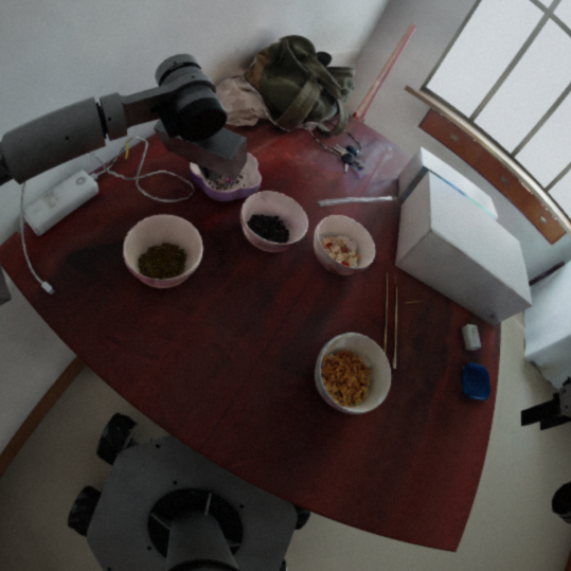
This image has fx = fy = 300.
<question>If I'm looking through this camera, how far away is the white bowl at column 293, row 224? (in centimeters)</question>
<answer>55.2 cm</answer>
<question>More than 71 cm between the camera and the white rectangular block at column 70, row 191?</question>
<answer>no</answer>
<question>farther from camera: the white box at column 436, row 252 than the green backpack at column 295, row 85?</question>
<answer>no</answer>
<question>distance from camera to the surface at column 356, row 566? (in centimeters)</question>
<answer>84.1 cm</answer>
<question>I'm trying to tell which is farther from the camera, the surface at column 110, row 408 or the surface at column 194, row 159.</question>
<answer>the surface at column 110, row 408</answer>
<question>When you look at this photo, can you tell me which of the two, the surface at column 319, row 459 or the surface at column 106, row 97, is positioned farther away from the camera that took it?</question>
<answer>the surface at column 319, row 459</answer>
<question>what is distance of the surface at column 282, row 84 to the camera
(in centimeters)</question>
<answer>69.3 cm</answer>
